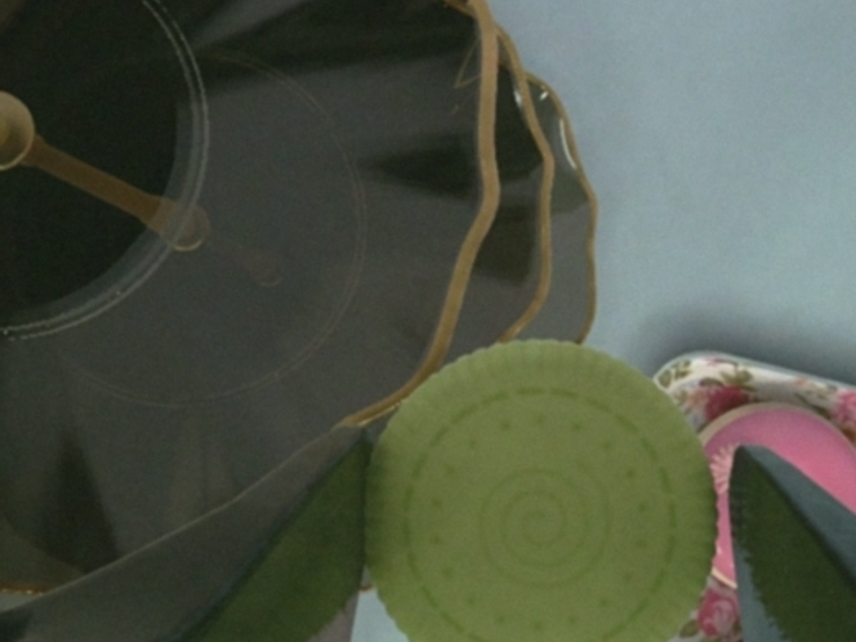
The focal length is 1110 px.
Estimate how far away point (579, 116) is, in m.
0.437
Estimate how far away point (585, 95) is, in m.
0.437
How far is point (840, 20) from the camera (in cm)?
44.0
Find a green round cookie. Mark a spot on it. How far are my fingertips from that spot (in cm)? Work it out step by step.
Where the fingertips would meet: pixel (541, 429), depth ≈ 14.2 cm
Green round cookie: pixel (525, 503), depth ≈ 14.4 cm
Forward = object depth - fingertip depth = 14.4 - 14.2 = 0.2 cm
Right of the fingertips ≈ -0.2 cm
Down from the fingertips ≈ 1.0 cm
Total distance = sqrt(forward^2 + right^2 + down^2) = sqrt(0.2^2 + (-0.2)^2 + 1.0^2) = 1.0 cm
